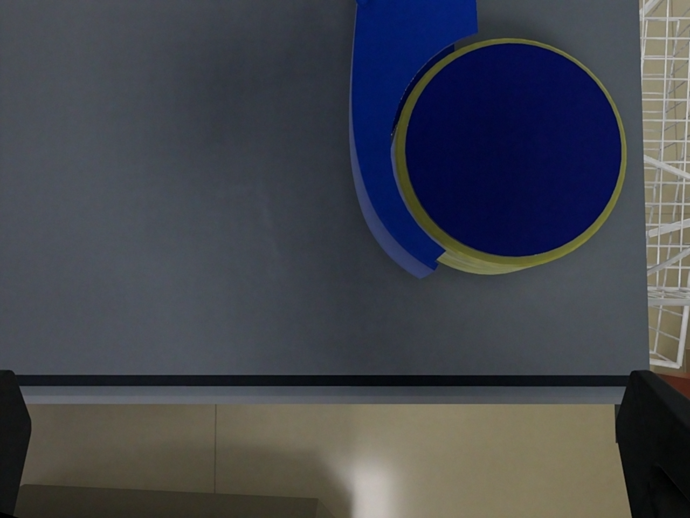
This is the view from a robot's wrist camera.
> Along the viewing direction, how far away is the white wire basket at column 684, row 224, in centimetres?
90.4 centimetres
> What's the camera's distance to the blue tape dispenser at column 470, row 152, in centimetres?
28.9 centimetres
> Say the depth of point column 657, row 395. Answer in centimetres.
11.6 centimetres
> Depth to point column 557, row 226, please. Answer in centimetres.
28.7 centimetres
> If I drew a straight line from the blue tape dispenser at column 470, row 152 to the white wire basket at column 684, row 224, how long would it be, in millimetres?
705 millimetres
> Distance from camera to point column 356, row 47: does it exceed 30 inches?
No
